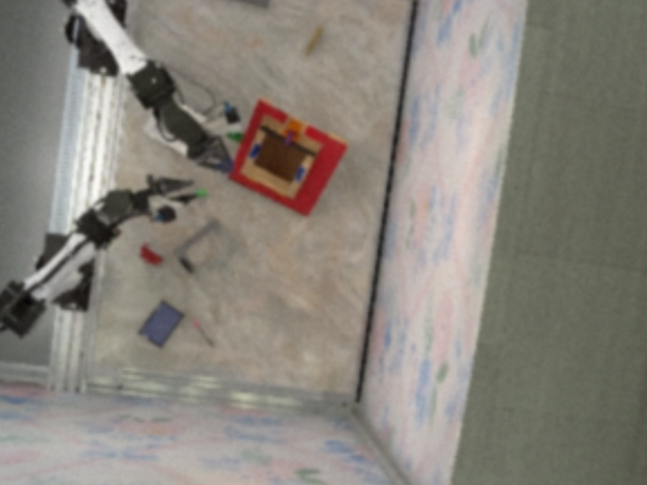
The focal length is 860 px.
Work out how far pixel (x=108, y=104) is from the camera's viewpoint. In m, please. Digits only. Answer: 2.32
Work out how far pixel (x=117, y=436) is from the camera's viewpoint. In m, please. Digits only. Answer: 1.85
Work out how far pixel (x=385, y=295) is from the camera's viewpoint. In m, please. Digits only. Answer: 2.33
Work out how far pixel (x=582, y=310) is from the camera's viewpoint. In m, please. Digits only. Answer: 3.22
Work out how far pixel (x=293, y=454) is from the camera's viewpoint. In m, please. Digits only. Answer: 1.88
